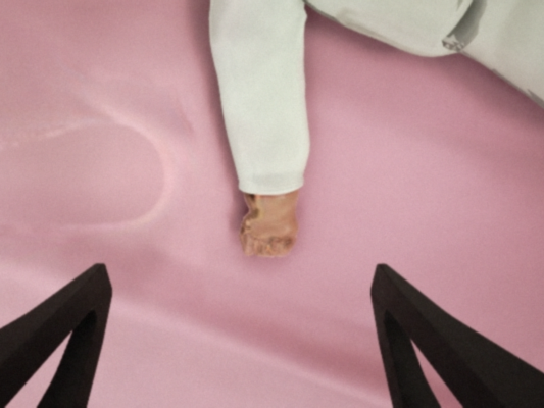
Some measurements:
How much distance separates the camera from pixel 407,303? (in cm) roughly 10.8 cm
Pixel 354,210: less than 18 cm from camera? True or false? false
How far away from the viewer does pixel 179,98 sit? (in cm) roughly 28.3 cm
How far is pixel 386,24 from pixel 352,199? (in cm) roughly 12.1 cm
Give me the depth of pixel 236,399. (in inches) roughly 14.4 in
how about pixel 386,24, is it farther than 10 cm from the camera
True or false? true
